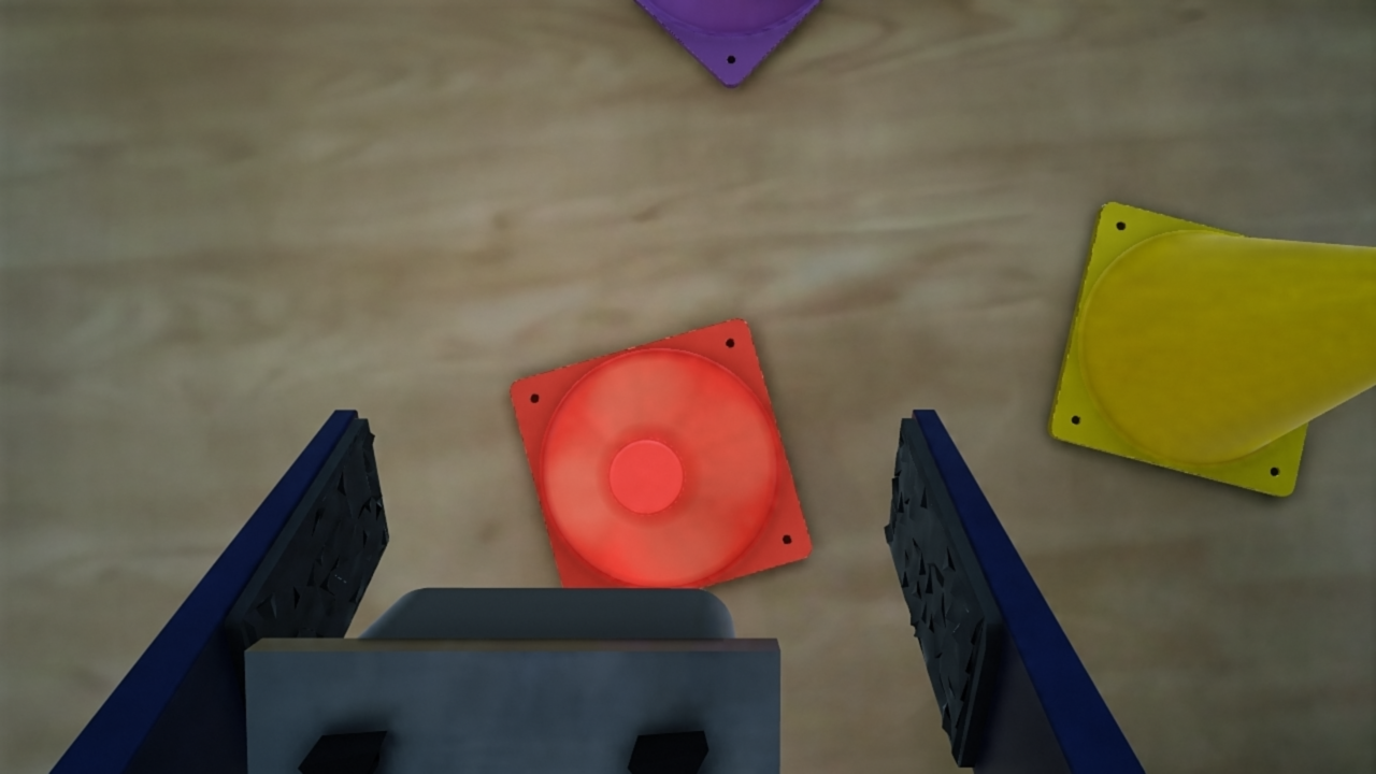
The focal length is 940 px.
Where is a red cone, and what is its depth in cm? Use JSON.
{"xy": [655, 434], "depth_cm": 32.1}
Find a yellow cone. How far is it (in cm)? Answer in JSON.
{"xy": [1237, 381], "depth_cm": 40.4}
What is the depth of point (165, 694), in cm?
10.0
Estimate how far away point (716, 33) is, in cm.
49.9
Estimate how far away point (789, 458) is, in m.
0.489
